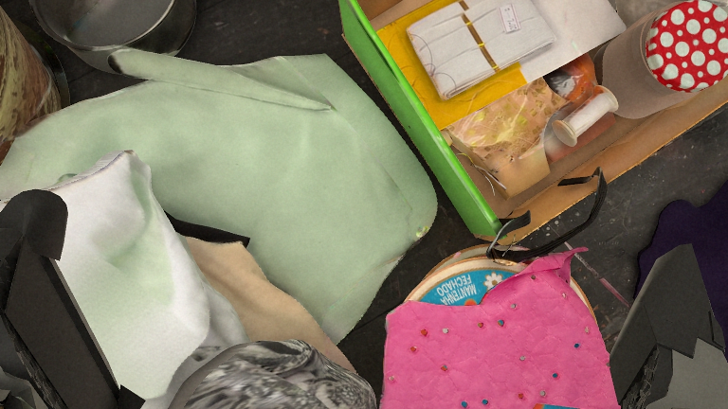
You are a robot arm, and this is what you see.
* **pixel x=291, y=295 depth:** 39 cm
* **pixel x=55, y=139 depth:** 39 cm
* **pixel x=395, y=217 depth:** 40 cm
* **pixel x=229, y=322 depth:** 34 cm
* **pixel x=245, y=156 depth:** 39 cm
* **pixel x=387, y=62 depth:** 34 cm
